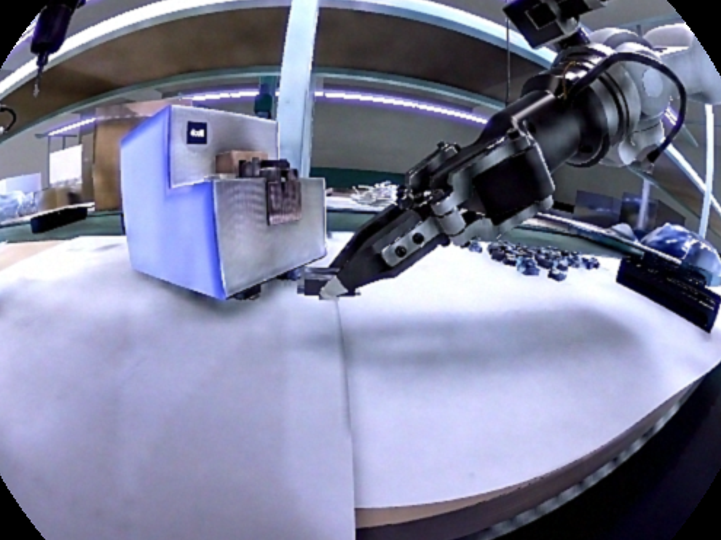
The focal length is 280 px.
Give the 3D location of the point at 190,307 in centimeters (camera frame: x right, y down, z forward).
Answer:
(-12.4, 2.7, 17.9)

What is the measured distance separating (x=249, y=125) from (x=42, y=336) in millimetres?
243

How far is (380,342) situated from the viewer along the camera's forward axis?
169mm

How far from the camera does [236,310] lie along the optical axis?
0.18 metres

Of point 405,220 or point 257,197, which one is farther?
point 257,197

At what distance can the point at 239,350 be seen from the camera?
0.469 feet

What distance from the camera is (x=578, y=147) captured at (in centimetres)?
12.8

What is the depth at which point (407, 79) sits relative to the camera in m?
0.70

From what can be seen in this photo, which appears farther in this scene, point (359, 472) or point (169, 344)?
point (169, 344)

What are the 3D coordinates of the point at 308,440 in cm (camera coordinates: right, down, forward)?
(-2.0, 6.5, 9.3)

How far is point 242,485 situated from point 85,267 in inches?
13.26

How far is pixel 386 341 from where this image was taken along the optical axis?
0.17 meters

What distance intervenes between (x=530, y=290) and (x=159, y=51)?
0.87 metres

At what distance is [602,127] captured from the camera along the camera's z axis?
11.0cm

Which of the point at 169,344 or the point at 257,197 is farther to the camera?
the point at 257,197

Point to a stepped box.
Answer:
(192, 187)

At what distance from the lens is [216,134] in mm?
190

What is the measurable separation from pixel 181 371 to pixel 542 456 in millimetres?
173

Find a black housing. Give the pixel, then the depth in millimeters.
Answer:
[675,294], 217 millimeters
